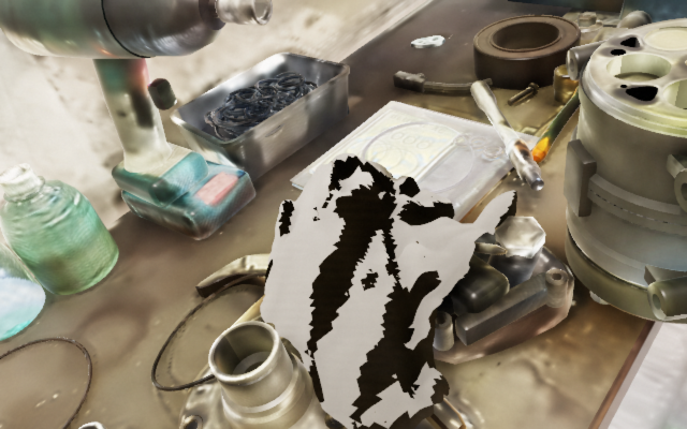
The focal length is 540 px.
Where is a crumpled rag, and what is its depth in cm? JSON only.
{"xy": [364, 313], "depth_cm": 28.2}
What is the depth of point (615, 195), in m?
0.264
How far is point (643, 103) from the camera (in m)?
0.238
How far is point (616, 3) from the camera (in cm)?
57.9
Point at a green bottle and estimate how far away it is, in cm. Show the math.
Location: (73, 253)
Opposite edges: (3, 170), (98, 281)
Size in the image = √((98 − 3)² + (281 − 170)²) = 146 px
Physical size ≈ 10.8 cm
Depth = focal length × physical size ÷ size in the image = 540 × 10.8 ÷ 146 = 39.9 cm
